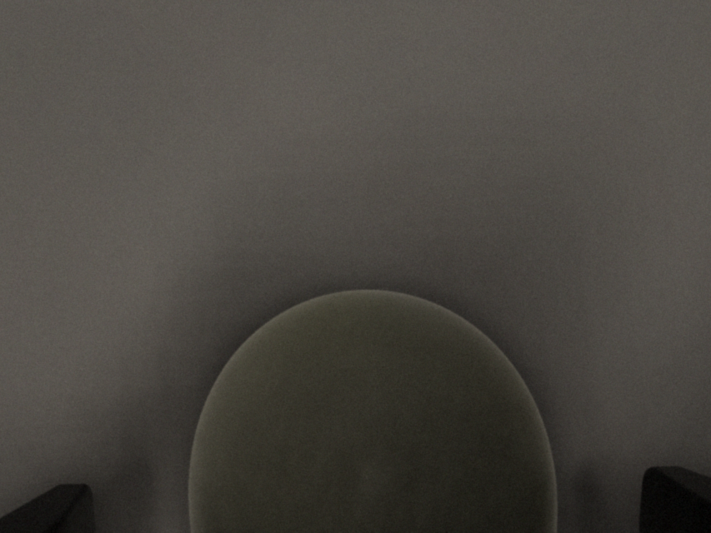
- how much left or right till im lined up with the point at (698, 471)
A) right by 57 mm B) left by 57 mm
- A
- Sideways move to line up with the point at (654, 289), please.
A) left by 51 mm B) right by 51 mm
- B
